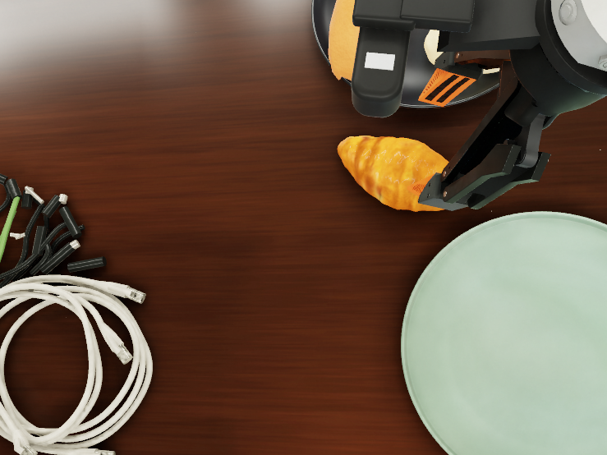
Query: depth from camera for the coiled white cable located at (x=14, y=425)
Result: approx. 653 millimeters
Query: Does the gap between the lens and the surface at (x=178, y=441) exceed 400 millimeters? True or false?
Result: true
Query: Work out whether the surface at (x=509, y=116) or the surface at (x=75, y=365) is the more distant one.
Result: the surface at (x=75, y=365)
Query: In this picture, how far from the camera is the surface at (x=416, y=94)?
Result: approx. 696 millimeters
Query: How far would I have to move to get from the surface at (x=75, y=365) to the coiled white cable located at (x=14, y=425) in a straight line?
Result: approx. 82 millimeters
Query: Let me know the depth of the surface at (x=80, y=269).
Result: approx. 714 millimeters
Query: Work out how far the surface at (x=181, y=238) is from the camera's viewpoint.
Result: approx. 712 millimeters
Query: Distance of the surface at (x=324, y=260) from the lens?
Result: approx. 677 millimeters
